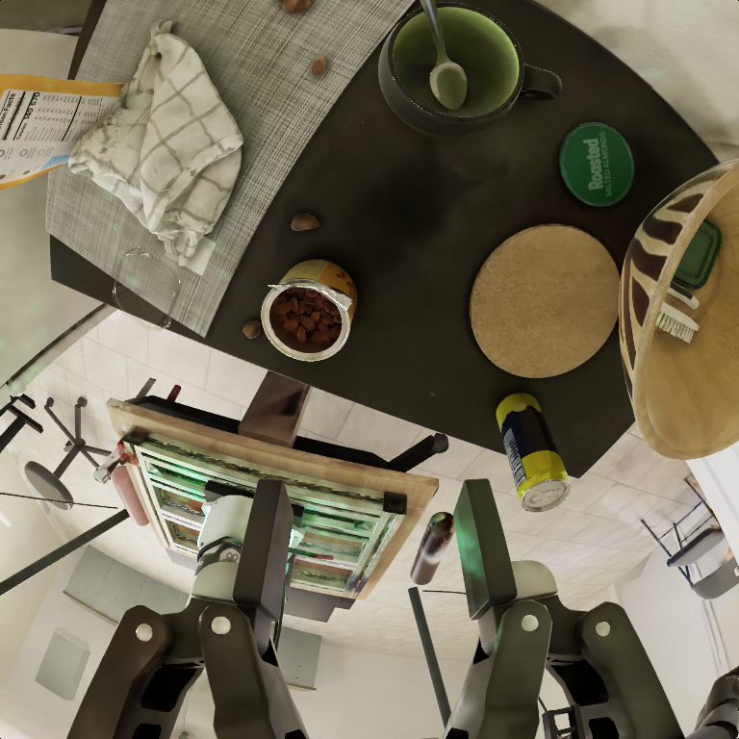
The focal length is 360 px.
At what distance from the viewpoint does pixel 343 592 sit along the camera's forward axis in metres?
0.761

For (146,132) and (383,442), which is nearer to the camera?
(146,132)

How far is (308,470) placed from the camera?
1.846 feet

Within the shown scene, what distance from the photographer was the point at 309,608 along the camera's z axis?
1064 millimetres

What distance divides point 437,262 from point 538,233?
0.107m

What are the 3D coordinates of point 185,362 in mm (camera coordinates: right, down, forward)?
(-773, -30, 1374)

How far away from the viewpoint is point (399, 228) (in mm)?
330

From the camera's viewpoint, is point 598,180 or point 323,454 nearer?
point 598,180

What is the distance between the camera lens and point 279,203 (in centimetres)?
32.3

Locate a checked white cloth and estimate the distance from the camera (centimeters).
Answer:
(169, 118), 22.9 centimeters

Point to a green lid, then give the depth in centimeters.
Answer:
(600, 171), 26.6 centimeters

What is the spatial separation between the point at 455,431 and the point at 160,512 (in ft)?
2.077

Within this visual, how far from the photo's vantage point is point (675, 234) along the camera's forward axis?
16.8 centimetres

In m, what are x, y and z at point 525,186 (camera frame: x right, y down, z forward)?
(0.150, -0.176, 0.292)

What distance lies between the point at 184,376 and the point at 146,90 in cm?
135.8

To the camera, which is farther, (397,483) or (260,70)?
(397,483)

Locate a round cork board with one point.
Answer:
[518,299]

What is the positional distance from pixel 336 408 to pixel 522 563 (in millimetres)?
1375

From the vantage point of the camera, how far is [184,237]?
323mm

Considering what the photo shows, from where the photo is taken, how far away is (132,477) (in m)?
0.653

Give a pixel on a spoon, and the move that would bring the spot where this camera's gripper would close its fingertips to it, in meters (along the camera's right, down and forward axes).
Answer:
(451, 95), offset (0.069, -0.271, 0.135)

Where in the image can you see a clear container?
(147, 293)
